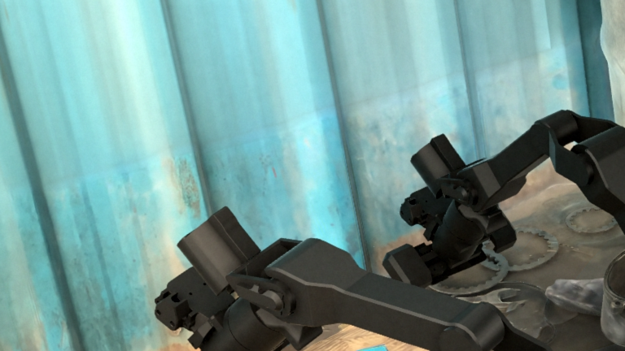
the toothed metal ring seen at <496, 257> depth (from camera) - 2.4 metres.
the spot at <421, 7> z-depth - 2.3 metres.
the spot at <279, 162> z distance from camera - 2.3 metres.
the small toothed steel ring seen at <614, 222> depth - 2.5 metres.
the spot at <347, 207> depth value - 2.3 metres.
